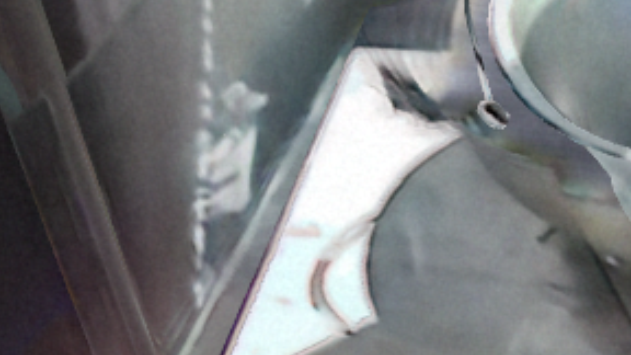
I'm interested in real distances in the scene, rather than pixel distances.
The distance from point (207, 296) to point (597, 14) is 401 mm.
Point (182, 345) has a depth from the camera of 1289 mm.
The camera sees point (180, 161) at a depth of 1186 mm.
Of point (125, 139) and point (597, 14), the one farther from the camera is point (125, 139).
